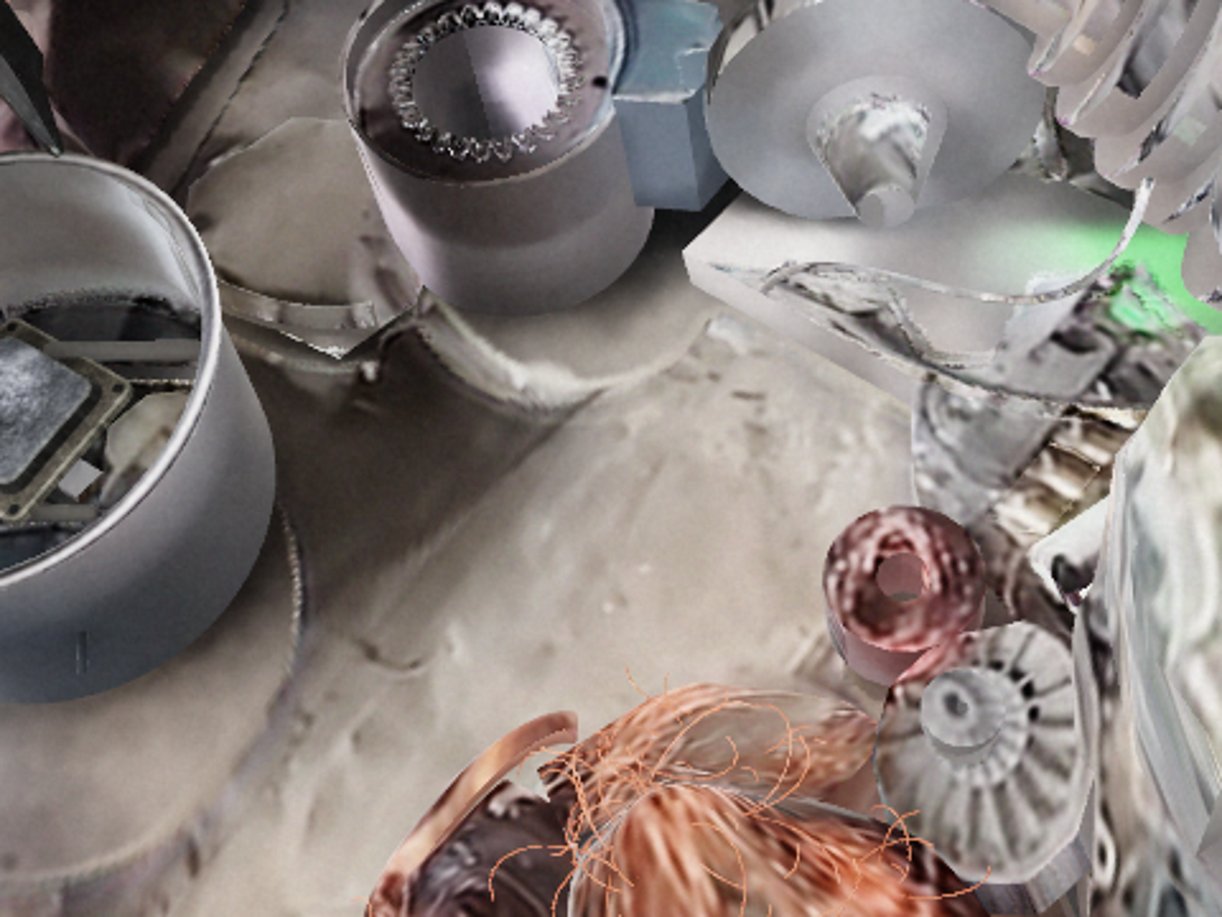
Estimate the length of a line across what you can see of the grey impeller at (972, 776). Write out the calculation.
Physical size ≈ 6.5 cm
Edge pixels: (881, 792), (1081, 759)
Apparent size = √((1081 − 881)² + (792 − 759)²) = 203 px
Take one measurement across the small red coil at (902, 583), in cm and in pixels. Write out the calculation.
Physical size ≈ 5.7 cm
Edge pixels: (827, 631), (972, 540)
Apparent size = √((972 − 827)² + (631 − 540)²) = 171 px
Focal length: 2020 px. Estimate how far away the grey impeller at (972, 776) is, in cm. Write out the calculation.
Depth = focal length × physical size ÷ apparent size = 2020 × 6.5 ÷ 203 = 64.7 cm
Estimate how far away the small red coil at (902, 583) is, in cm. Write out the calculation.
Depth = focal length × physical size ÷ apparent size = 2020 × 5.7 ÷ 171 = 67.3 cm
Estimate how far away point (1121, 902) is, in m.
0.593
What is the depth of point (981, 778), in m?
0.623
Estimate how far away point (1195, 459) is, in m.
0.523
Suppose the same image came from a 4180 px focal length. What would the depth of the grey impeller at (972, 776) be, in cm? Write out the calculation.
Depth = focal length × physical size ÷ apparent size = 4180 × 6.5 ÷ 203 = 133.8 cm
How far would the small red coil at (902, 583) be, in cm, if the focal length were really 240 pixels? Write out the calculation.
Depth = focal length × physical size ÷ apparent size = 240 × 5.7 ÷ 171 = 8.0 cm
